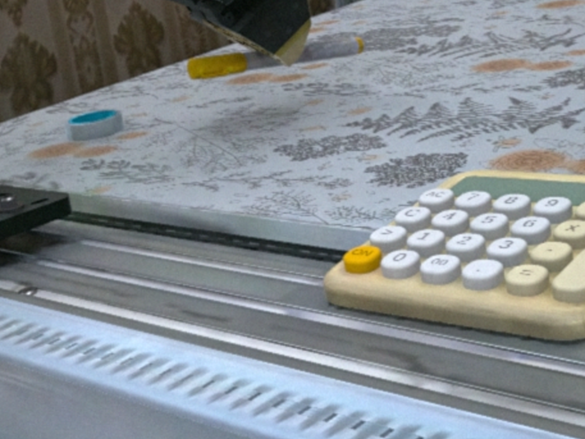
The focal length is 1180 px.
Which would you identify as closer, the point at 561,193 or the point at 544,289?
the point at 544,289

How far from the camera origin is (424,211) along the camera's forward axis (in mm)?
520

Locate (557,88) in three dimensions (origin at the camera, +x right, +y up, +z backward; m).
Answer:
(0.173, 0.085, -0.779)

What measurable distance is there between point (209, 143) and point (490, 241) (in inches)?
13.06

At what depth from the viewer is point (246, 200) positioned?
0.652 m

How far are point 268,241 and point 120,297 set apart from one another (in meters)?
0.121

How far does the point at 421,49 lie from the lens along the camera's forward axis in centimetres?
98.2

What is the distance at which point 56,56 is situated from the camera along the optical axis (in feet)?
3.695

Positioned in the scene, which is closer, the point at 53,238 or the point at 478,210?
the point at 478,210

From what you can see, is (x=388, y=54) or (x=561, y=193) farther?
(x=388, y=54)

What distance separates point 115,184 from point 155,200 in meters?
0.056

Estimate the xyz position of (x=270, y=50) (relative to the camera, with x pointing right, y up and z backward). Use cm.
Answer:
(-1.4, 11.1, -77.9)

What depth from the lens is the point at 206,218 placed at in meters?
0.647

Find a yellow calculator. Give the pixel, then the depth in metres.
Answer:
(562, 289), 0.431 metres

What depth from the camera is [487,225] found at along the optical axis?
19.40 inches

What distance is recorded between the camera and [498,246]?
47.3cm

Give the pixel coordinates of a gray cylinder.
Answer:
[307,55]

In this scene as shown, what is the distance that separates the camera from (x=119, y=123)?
866 mm

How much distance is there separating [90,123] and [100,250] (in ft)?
0.854
